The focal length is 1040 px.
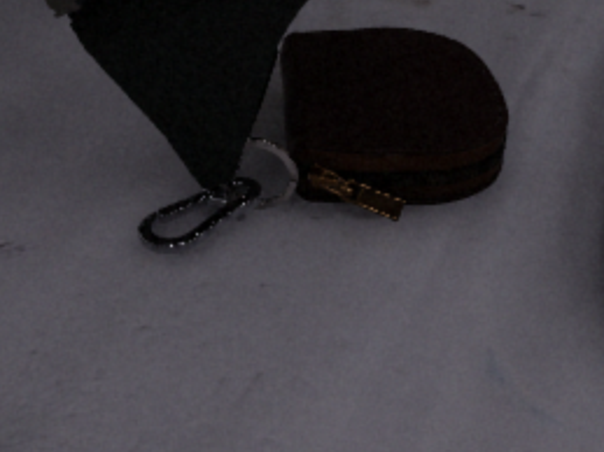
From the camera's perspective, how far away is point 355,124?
38.9cm

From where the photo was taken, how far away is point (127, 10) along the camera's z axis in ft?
1.051

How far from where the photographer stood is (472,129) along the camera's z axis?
386 mm

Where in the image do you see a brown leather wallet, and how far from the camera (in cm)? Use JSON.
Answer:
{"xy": [364, 101], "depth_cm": 40.3}

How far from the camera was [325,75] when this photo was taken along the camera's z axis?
420 millimetres

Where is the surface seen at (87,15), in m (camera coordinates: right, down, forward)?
(-0.065, -0.065, 0.323)

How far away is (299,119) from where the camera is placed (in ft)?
1.278

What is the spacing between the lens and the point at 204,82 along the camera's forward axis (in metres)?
0.344

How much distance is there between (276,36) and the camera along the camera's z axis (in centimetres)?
32.8

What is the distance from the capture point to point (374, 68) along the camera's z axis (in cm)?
42.6
